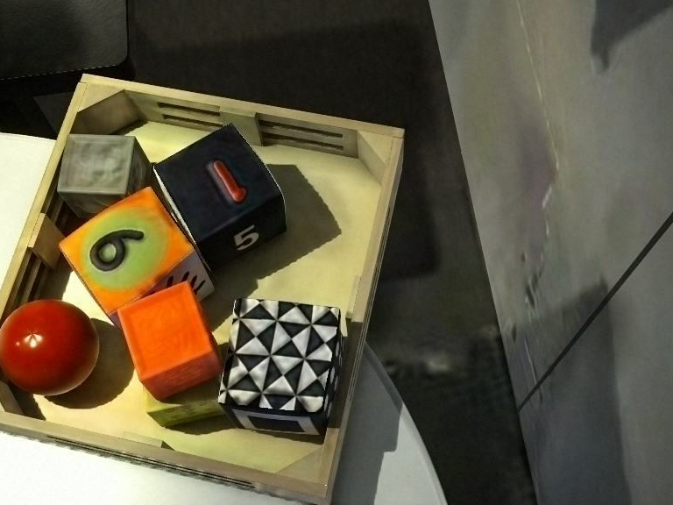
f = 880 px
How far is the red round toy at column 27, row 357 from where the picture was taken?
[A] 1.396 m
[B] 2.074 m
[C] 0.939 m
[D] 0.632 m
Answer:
[D]
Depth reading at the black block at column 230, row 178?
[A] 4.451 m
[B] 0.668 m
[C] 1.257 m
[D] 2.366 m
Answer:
[B]
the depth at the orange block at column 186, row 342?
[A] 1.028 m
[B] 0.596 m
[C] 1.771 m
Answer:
[B]
